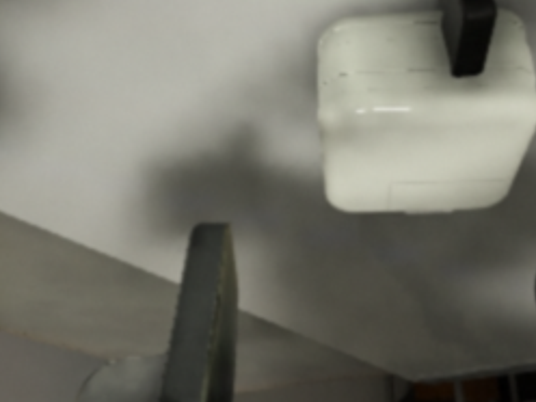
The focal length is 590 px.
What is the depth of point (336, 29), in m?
0.125
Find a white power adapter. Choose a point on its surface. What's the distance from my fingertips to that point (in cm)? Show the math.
Where the fingertips would meet: pixel (390, 237), depth: about 11.7 cm
White power adapter: pixel (416, 135), depth: about 11.9 cm
Ahead = object depth - fingertip depth = 11.9 - 11.7 = 0.2 cm
Right of the fingertips: about 0.6 cm
Down from the fingertips: about -2.0 cm
Distance = sqrt(ahead^2 + right^2 + down^2) = sqrt(0.2^2 + 0.6^2 + (-2.0)^2) = 2.1 cm
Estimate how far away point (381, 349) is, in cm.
35.2
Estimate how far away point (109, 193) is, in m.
0.197
